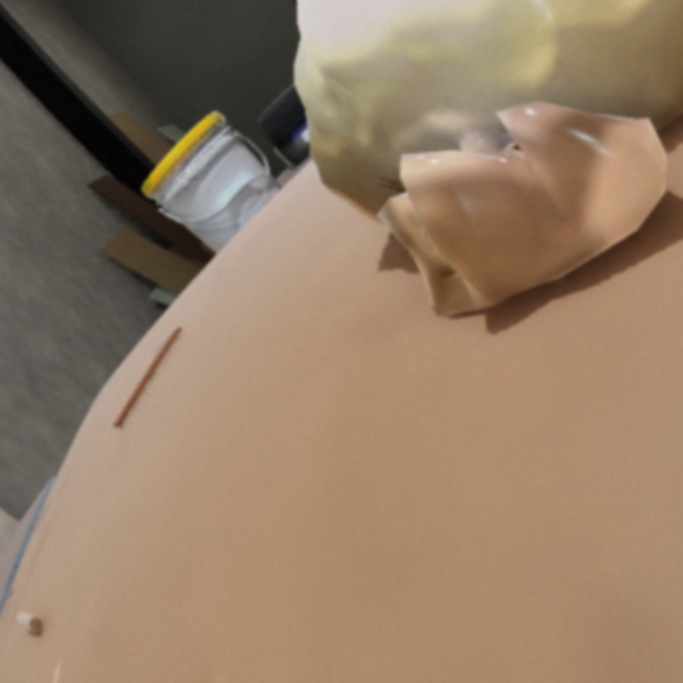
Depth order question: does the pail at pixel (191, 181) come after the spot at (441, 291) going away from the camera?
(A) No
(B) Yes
(B) Yes
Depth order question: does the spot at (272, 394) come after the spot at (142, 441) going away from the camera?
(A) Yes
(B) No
(B) No
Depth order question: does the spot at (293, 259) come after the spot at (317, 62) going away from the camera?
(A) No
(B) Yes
(B) Yes
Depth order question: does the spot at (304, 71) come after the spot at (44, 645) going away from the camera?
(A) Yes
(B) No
(B) No
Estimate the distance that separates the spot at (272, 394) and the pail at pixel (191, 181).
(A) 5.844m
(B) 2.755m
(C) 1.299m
(C) 1.299m
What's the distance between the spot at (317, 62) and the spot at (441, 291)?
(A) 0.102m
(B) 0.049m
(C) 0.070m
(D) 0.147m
(B) 0.049m
